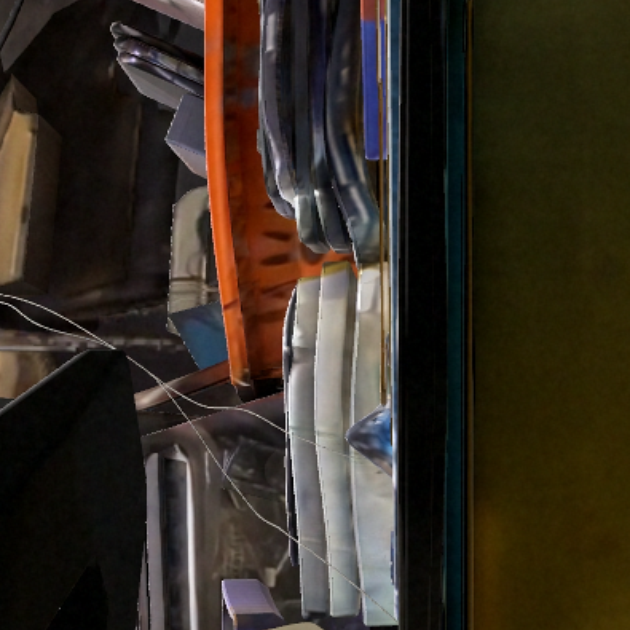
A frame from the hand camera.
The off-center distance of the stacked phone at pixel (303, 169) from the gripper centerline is 2.9 centimeters to the left.
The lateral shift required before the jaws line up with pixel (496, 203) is 0.8 centimeters to the right.
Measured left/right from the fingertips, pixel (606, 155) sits 1.8 centimeters to the right.
